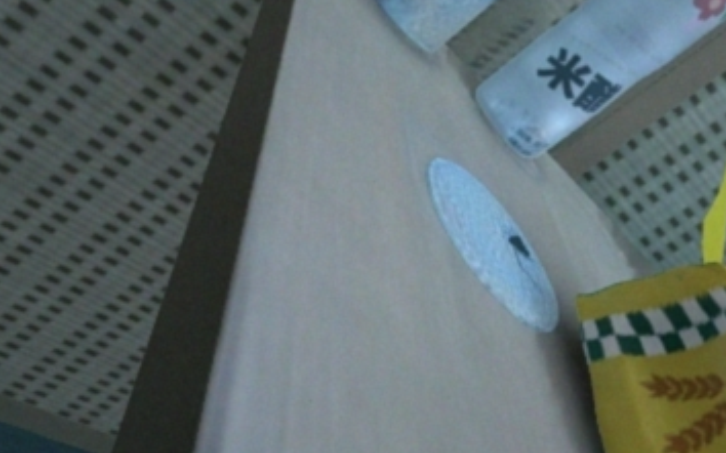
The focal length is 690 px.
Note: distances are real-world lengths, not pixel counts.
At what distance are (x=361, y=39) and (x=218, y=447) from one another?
0.21 meters

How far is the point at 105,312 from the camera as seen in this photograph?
713 mm

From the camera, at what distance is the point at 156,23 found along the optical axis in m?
0.51

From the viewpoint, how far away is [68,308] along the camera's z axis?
70.4 cm

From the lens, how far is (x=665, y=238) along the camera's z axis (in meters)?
0.67

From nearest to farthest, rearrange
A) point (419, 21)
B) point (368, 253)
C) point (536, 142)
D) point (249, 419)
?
point (249, 419), point (368, 253), point (419, 21), point (536, 142)

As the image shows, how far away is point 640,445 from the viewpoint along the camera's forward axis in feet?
0.65

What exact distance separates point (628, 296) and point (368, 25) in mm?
160

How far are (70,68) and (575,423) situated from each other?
46.5cm

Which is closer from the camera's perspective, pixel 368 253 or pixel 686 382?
pixel 368 253

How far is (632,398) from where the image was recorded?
0.686 ft

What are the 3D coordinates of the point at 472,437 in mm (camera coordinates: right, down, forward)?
(25, 47, 157)

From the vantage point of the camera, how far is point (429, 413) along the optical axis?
0.490 ft

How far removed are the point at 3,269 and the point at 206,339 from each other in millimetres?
619

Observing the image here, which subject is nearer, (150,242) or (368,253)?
(368,253)

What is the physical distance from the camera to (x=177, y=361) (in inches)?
4.79

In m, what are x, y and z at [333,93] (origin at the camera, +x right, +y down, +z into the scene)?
(-0.009, -0.043, 0.218)

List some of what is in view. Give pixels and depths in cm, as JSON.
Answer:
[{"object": "white round disc", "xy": [505, 267], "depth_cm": 23.8}, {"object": "white bottle", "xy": [562, 64], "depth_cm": 35.4}]
